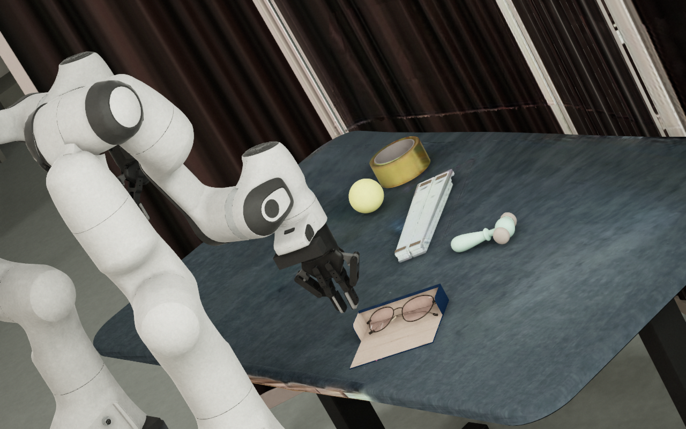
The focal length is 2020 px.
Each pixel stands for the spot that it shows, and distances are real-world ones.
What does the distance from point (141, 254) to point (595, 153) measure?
107.4 centimetres

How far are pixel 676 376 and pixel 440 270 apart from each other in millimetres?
504

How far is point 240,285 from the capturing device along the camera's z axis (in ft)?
13.797

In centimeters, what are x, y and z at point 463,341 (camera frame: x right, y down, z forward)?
(20.6, 21.8, 347.2)

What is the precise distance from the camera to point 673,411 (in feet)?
14.696

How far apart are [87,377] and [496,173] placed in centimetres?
93.2

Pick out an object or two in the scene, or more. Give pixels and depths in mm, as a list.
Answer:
- yellow ball (361, 196): 4168 mm
- light green toy hammer (507, 228): 3735 mm
- long white flat bar (416, 232): 3940 mm
- yellow tape roll (389, 173): 4255 mm
- eyeglasses (409, 313): 3629 mm

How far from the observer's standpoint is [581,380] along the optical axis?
318.7 cm

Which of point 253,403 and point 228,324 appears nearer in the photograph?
point 253,403

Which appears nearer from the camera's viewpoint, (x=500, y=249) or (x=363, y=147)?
(x=500, y=249)

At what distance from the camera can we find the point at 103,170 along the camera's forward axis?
3200 mm

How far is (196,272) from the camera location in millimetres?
4399

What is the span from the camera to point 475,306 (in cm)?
357.2

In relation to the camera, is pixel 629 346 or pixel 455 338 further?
pixel 629 346

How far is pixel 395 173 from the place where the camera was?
4.252 m

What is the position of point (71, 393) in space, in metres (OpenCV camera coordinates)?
(-0.500, 0.330, 3.727)

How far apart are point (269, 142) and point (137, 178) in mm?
391

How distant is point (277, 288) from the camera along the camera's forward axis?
409.5 cm
